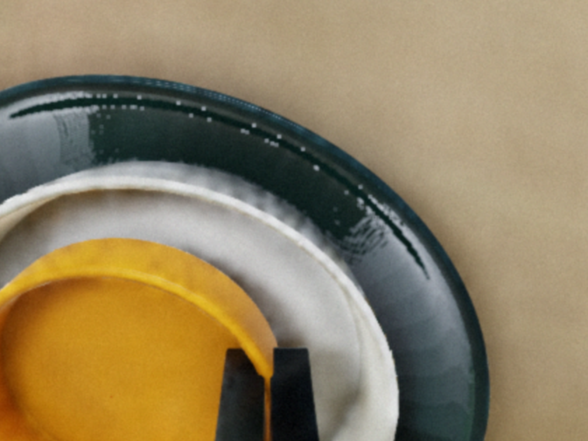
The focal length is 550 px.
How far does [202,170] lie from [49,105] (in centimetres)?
2.9

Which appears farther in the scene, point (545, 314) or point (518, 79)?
point (545, 314)

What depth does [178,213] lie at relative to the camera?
107 millimetres

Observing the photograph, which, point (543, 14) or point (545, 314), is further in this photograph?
point (545, 314)

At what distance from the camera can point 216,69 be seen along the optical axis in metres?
0.10

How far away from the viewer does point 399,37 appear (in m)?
0.10

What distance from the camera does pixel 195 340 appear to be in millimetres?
107

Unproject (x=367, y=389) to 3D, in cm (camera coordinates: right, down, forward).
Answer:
(1.5, 3.4, 11.9)

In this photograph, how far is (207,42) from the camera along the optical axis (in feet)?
0.33

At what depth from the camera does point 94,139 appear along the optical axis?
3.93 inches

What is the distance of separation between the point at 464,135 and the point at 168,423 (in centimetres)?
8.2

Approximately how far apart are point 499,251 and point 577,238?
0.02m

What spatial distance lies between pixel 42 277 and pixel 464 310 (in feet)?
0.23

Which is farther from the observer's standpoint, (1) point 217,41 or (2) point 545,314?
(2) point 545,314

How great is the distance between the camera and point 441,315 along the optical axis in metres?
0.11

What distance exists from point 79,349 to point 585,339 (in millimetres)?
107

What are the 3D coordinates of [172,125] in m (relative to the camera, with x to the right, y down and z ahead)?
(-0.022, -0.017, 0.096)

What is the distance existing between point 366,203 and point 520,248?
0.136ft

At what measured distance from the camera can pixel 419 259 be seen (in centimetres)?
9.9

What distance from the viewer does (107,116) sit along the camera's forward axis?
3.71 inches

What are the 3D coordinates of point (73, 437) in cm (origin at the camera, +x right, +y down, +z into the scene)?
(-4.6, 4.4, 11.9)
